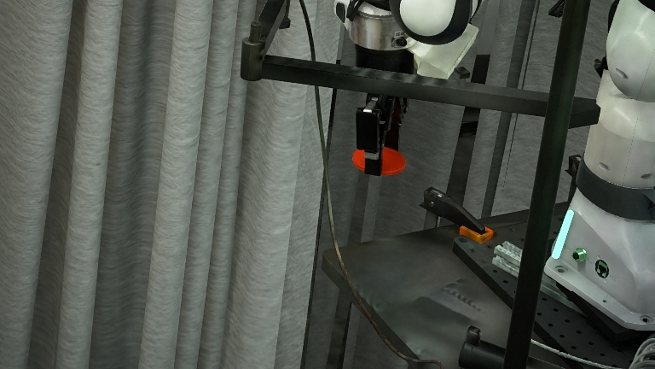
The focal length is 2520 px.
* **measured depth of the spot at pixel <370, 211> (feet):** 12.9
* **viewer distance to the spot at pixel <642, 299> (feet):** 10.0
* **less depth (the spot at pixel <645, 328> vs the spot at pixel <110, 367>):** spot at pixel <645, 328>
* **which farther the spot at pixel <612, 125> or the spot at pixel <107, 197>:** spot at pixel <107, 197>
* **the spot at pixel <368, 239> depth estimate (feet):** 13.0
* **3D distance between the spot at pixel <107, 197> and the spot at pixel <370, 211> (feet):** 1.6
